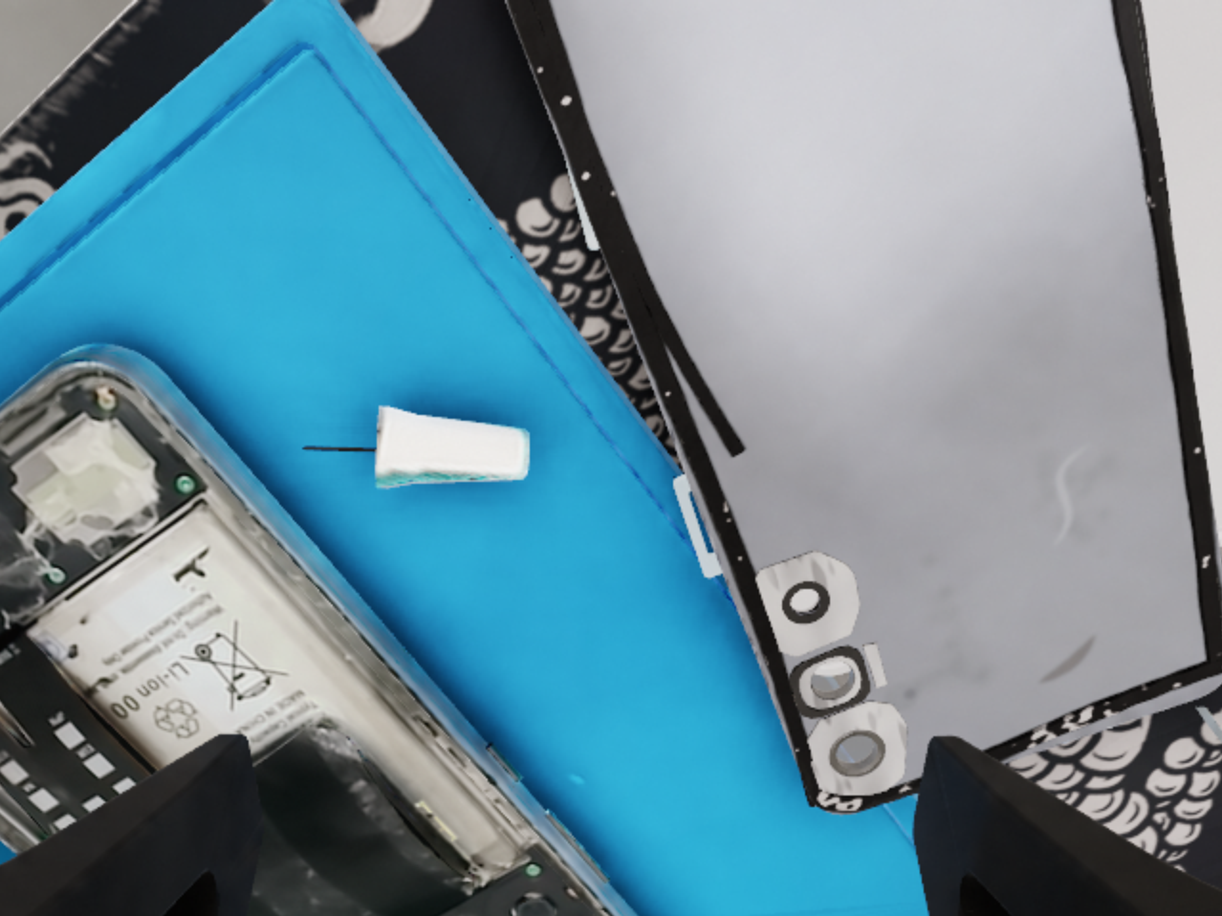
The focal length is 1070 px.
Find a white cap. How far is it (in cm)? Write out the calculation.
Location: (417, 444)
Edges: (302, 447), (529, 447)
Size in the image = 529 - 302 = 227 px
Physical size: about 3.3 cm
Depth = focal length * physical size / size in the image = 1070 * 3.3 / 227 = 15.6 cm
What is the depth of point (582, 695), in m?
0.183
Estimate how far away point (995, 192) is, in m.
0.140
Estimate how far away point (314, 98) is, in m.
0.143
